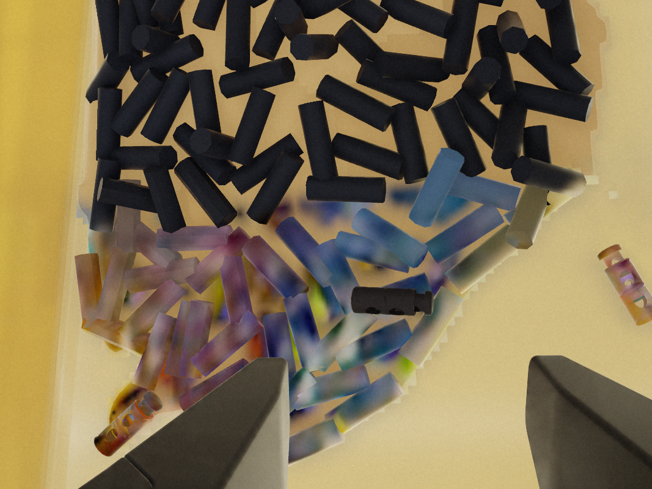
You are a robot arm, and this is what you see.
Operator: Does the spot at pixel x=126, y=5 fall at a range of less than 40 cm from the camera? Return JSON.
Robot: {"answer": true}
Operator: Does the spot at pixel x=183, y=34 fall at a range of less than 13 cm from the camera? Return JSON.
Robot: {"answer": false}
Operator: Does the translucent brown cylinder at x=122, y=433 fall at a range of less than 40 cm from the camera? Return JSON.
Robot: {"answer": true}
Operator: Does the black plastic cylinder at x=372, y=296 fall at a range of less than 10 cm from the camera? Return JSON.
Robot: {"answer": false}
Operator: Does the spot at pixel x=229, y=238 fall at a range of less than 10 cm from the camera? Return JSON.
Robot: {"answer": false}
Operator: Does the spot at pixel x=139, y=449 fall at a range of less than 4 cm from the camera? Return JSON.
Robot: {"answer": false}
